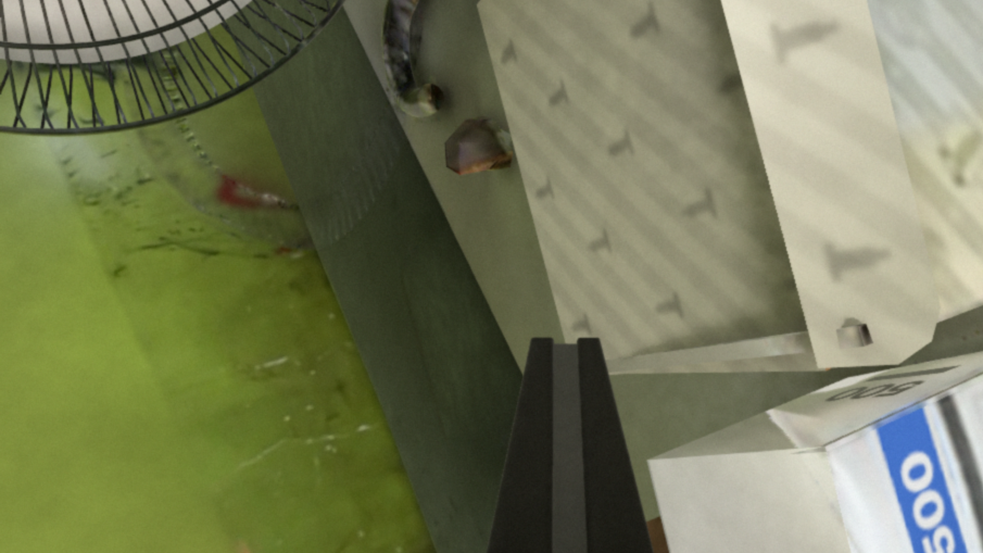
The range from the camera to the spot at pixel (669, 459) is 24 cm.
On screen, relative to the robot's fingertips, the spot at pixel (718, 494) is lower.
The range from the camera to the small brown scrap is 47 cm.
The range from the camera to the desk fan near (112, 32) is 35 cm.
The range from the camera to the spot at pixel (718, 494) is 22 cm.
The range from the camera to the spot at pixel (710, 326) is 20 cm.
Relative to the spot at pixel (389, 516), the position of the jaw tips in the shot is higher.
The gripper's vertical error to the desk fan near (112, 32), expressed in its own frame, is 4 cm up.
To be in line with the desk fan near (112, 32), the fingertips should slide 19 cm to the left.
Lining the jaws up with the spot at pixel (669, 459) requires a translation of 3 cm to the right and 6 cm down.
